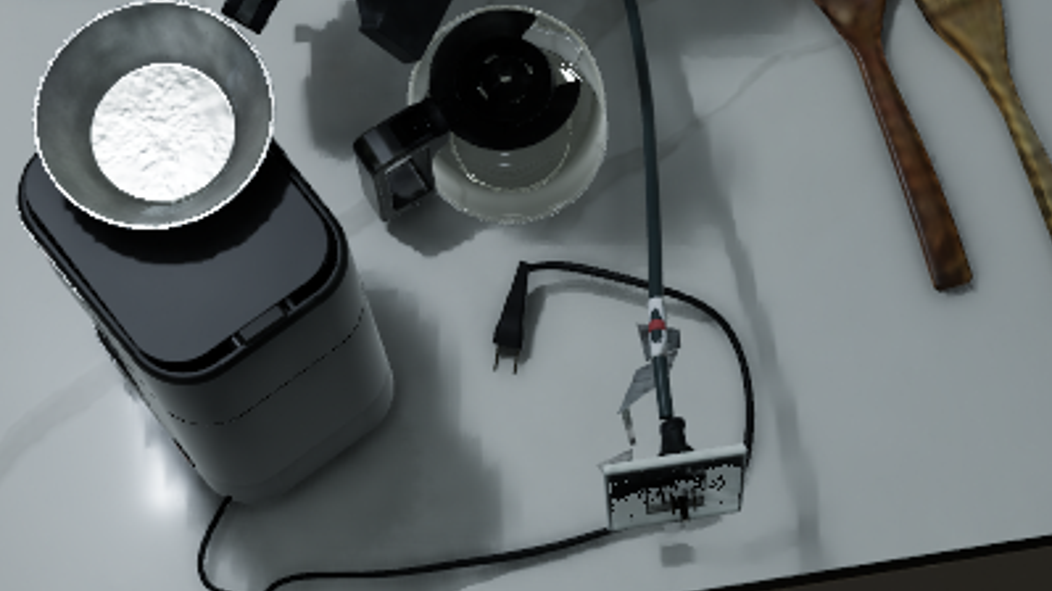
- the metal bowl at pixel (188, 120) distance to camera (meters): 1.7
